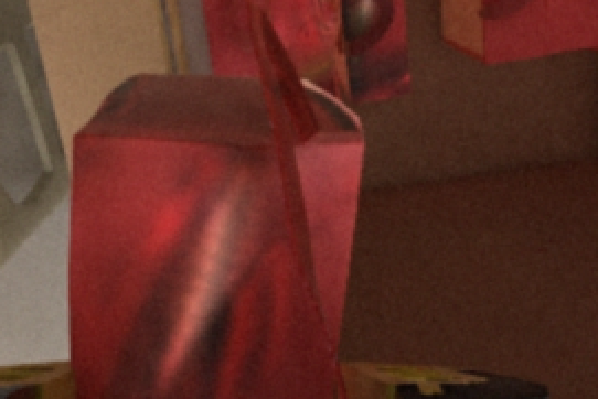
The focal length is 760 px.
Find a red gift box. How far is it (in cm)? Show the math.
Location: (215, 331)
Opposite edges: (70, 204), (355, 216)
Apparent span = sqrt((355 - 70)**2 + (216 - 204)**2) = 285 px
Actual span ~ 5.8 cm
Depth = focal length * actual span / apparent span = 760 * 5.8 / 285 = 15.5 cm
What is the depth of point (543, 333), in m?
0.562
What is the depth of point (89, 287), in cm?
15.8
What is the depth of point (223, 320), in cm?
16.0
